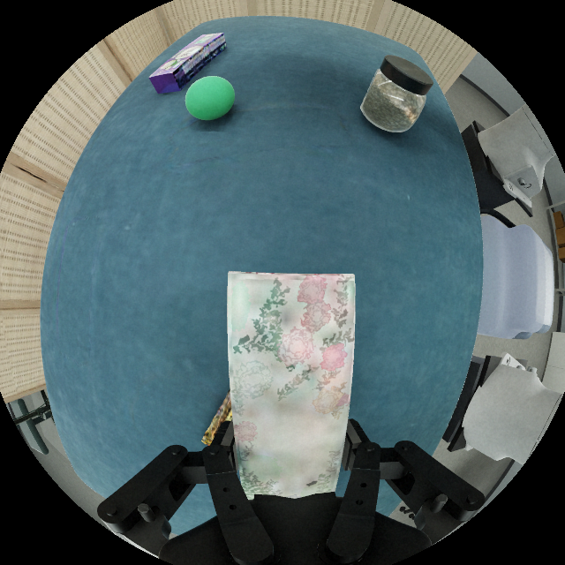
the green ball near <202, 106> horizontal side vs hand	left
the glass jar near <394, 99> fingertip range (mm)	330
remaining stroke from the gripper tips to the green ball near <202, 106> (mm)	30
